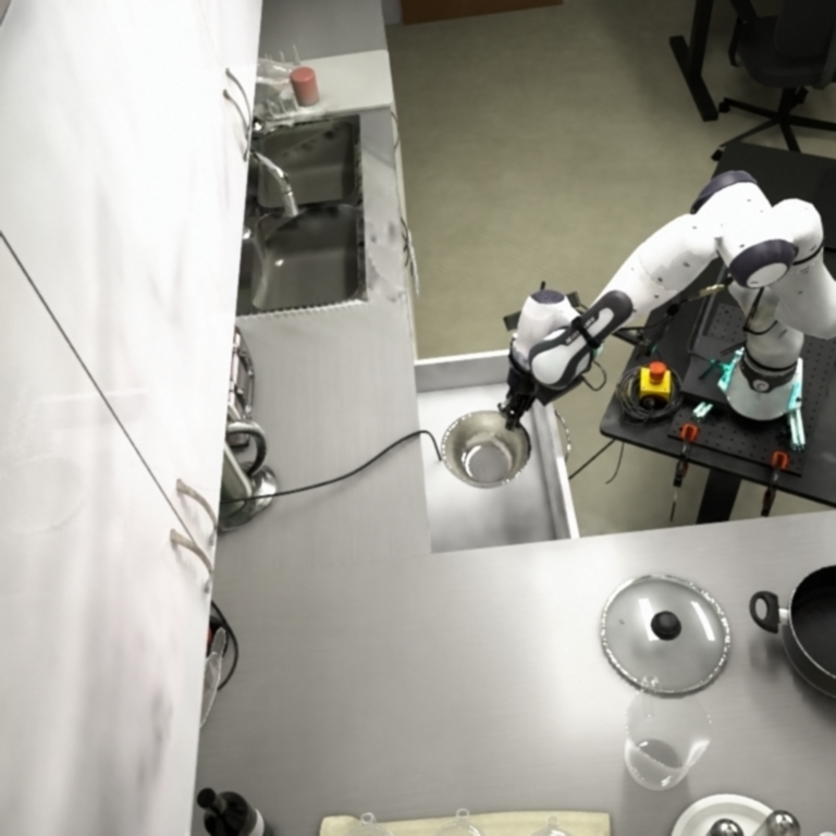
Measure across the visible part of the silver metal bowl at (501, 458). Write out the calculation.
True size ≈ 19.6 cm
Edge pixels: (446, 429), (523, 468)
Size in the image = √((523 − 446)² + (468 − 429)²) = 86 px
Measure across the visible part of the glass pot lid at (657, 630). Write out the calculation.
True size ≈ 24.6 cm
Edge pixels: (601, 624), (729, 639)
Size in the image = √((729 − 601)² + (639 − 624)²) = 129 px
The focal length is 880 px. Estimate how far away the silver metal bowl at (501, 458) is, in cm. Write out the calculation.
Distance from the camera = focal length × true size ÷ size in the image = 880 × 19.6 ÷ 86 = 200.6 cm
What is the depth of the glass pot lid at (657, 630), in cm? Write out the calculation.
Distance from the camera = focal length × true size ÷ size in the image = 880 × 24.6 ÷ 129 = 167.8 cm
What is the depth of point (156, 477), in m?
1.18
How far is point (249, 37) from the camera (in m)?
2.21
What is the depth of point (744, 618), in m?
1.76
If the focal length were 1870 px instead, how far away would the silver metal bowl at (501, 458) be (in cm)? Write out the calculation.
Distance from the camera = focal length × true size ÷ size in the image = 1870 × 19.6 ÷ 86 = 426.2 cm
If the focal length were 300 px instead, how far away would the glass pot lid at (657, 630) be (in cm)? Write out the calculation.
Distance from the camera = focal length × true size ÷ size in the image = 300 × 24.6 ÷ 129 = 57.2 cm
